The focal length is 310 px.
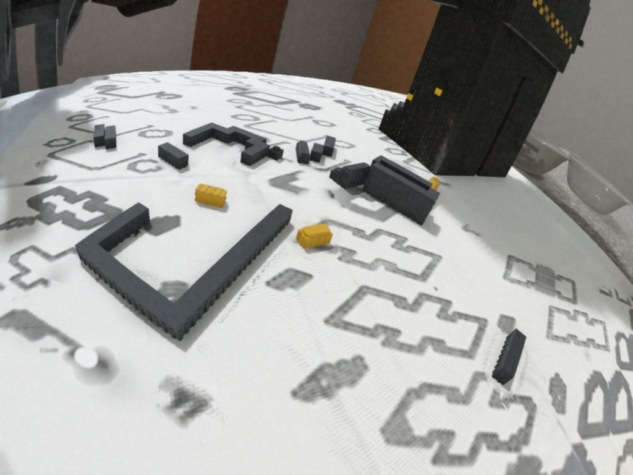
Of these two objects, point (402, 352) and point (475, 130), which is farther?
point (475, 130)

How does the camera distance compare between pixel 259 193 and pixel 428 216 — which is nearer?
pixel 259 193

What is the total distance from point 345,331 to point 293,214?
0.223 ft

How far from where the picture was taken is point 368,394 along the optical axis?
92 millimetres

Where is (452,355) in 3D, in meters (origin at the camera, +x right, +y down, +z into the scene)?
(0.056, 0.048, 0.111)

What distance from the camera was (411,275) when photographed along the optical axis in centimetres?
14.2

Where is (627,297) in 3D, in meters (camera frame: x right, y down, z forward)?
(0.325, 0.063, 0.199)

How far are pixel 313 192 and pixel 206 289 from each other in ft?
0.310

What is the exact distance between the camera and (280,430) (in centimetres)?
7.7

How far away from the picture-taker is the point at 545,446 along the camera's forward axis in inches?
3.20

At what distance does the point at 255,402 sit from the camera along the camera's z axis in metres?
0.081

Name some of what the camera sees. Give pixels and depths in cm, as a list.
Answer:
- translucent grey bowl (591,190): 38.9 cm

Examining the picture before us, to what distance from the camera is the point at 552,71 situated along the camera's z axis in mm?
220

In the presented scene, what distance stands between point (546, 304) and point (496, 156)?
178mm

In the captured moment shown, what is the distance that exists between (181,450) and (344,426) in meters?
0.048

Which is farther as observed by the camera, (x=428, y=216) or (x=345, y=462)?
(x=428, y=216)

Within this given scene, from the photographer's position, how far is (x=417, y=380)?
0.099m

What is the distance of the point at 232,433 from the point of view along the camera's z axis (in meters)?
0.072
